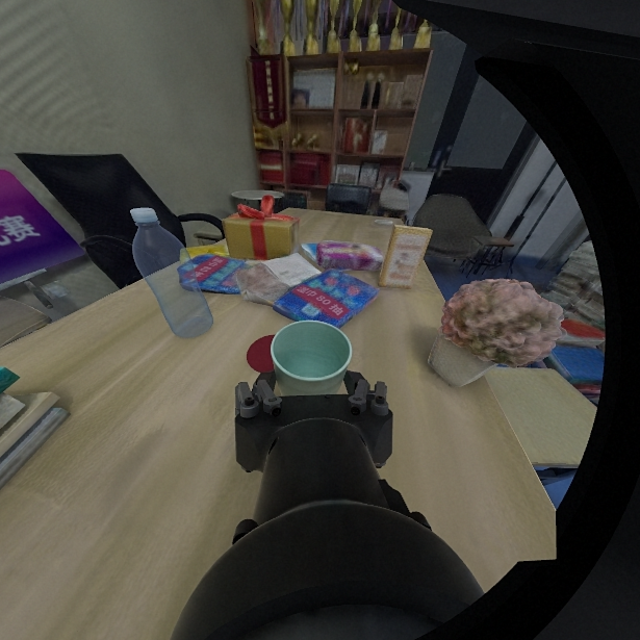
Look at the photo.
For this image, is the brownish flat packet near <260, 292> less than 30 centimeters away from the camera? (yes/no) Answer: No
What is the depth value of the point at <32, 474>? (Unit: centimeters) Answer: ~20.3 centimeters
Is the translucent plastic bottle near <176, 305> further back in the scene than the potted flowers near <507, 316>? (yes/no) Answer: Yes
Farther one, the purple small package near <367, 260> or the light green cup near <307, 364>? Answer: The purple small package
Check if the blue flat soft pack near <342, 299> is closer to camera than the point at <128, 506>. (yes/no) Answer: No
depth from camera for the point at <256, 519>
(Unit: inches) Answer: ~2.2 inches
